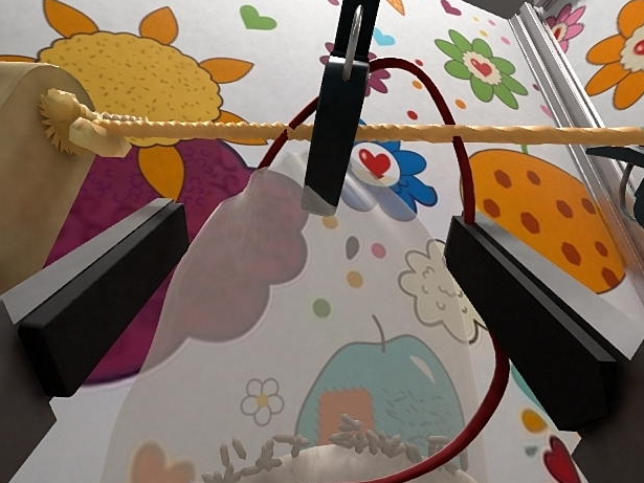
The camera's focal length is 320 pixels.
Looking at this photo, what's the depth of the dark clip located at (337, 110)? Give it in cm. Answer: 6.1 cm
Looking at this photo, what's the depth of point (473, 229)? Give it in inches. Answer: 2.8 in
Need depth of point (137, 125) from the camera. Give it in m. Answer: 0.074 m
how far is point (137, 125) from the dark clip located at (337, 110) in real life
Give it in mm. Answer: 49 mm
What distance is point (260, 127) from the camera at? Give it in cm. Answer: 7.5 cm
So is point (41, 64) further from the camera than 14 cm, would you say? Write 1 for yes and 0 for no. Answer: 0
